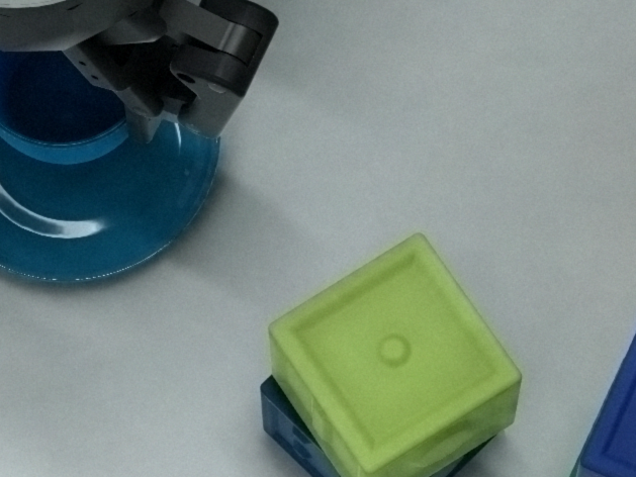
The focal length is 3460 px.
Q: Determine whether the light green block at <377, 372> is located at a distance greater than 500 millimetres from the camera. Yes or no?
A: yes
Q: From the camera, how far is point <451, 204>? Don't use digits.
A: one thousand one hundred twenty-five millimetres
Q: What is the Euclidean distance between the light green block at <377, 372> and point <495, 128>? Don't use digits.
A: one hundred fifty-six millimetres
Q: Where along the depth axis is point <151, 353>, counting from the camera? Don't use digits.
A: one thousand one hundred eleven millimetres
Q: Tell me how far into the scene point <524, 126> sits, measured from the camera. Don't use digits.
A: one thousand one hundred thirty-three millimetres
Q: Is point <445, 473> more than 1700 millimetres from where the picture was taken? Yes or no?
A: no
